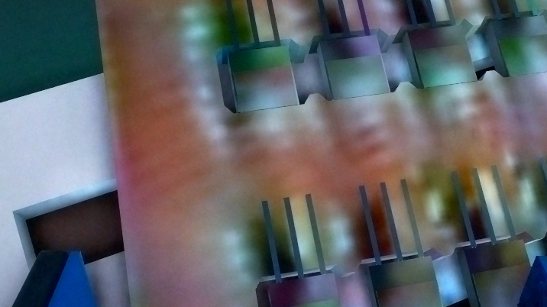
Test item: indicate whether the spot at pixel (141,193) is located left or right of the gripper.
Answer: left
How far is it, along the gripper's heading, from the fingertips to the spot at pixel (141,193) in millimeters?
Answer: 21
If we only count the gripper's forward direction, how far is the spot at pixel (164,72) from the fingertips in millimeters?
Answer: 47
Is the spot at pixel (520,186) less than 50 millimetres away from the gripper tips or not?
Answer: Nope
